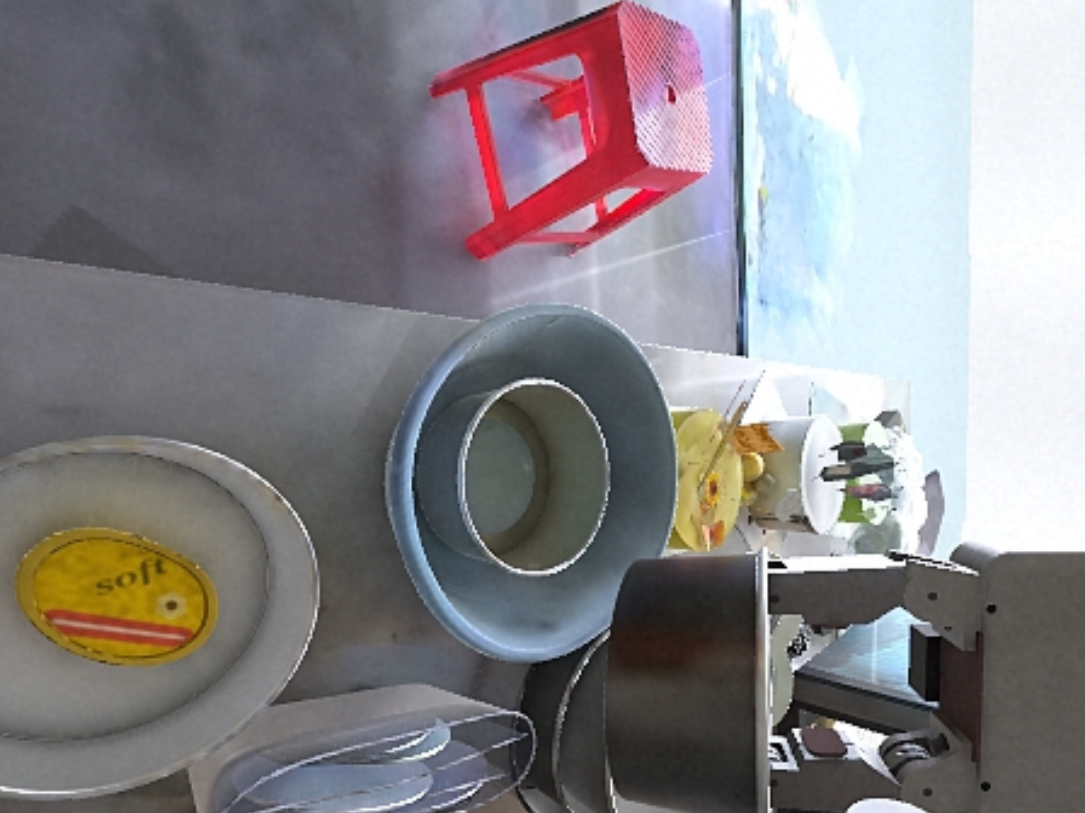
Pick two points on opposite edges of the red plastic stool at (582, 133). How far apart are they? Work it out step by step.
True span ≈ 48.3 cm
Edges: (484, 173), (704, 84)
Span in pixels = √((704 − 484)² + (173 − 84)²) = 237 px
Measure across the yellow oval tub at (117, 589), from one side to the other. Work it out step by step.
True span ≈ 7.1 cm
Edges: (94, 659), (136, 534)
Span in pixels = √((136 − 94)² + (659 − 534)²) = 132 px
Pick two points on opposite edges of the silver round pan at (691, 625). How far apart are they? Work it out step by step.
True span ≈ 7.9 cm
Edges: (603, 693), (769, 693)
Span in pixels = 769 − 603 = 166 px
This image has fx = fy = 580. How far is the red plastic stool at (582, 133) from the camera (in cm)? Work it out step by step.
Distance = focal length × true span / span in pixels = 580 × 48.3 / 237 = 118.2 cm
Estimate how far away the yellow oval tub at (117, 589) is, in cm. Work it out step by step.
Distance = focal length × true span / span in pixels = 580 × 7.1 / 132 = 31.2 cm
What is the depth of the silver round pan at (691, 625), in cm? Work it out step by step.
Distance = focal length × true span / span in pixels = 580 × 7.9 / 166 = 27.6 cm
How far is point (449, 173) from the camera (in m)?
1.284
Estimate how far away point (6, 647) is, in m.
0.328
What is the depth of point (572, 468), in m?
0.609
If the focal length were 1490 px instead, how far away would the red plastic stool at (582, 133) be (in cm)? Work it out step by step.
Distance = focal length × true span / span in pixels = 1490 × 48.3 / 237 = 303.7 cm
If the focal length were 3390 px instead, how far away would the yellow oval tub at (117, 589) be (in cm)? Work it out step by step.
Distance = focal length × true span / span in pixels = 3390 × 7.1 / 132 = 182.3 cm
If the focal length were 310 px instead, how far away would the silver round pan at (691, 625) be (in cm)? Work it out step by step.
Distance = focal length × true span / span in pixels = 310 × 7.9 / 166 = 14.8 cm
